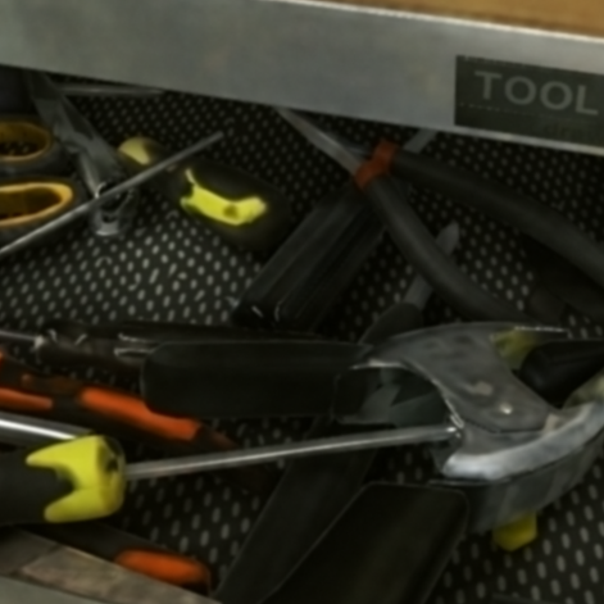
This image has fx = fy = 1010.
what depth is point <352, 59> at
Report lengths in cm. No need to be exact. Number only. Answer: 31
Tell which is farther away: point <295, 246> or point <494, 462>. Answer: point <295, 246>
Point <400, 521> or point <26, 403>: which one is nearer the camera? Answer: point <400, 521>
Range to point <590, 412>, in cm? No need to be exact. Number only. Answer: 27
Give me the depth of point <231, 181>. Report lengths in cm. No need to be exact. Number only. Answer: 36
